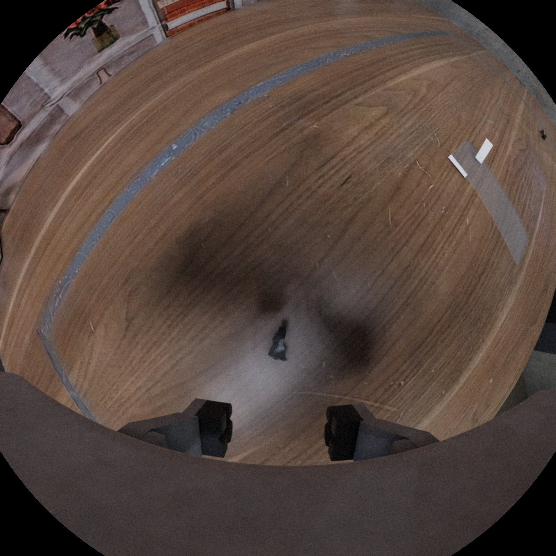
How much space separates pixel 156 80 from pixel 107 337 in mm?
313

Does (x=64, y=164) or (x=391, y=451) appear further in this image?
(x=64, y=164)

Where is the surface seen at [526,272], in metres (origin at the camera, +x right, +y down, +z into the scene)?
(0.312, -0.007, 0.159)

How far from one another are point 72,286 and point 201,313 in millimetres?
157

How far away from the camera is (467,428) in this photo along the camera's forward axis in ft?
0.490

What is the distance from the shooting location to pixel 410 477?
0.076 ft

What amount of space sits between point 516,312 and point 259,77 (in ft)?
1.307

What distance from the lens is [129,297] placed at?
0.165 m

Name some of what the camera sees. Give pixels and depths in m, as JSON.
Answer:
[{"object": "clear film strip", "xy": [464, 153], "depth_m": 0.165}]

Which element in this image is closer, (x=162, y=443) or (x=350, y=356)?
(x=162, y=443)

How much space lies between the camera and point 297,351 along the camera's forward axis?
0.160m

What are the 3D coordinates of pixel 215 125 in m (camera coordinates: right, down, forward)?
(-0.059, -0.143, 0.174)

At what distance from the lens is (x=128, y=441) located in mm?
31

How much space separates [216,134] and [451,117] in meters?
0.285

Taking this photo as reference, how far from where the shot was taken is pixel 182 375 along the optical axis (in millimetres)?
160

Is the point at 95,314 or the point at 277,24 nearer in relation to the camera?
the point at 95,314

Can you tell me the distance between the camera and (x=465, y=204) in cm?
16.5

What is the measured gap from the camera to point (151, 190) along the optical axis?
17.0 centimetres
